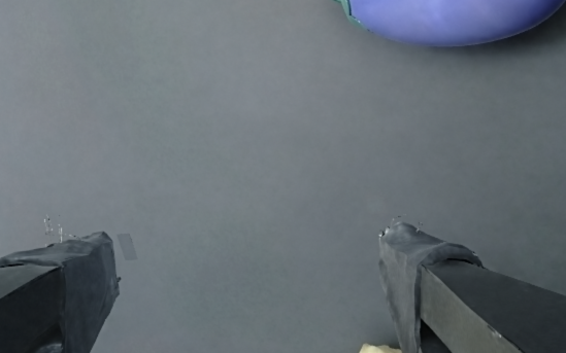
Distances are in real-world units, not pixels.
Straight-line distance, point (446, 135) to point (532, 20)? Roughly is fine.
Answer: 6cm
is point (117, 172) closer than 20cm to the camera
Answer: No
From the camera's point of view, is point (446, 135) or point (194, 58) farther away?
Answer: Point (194, 58)
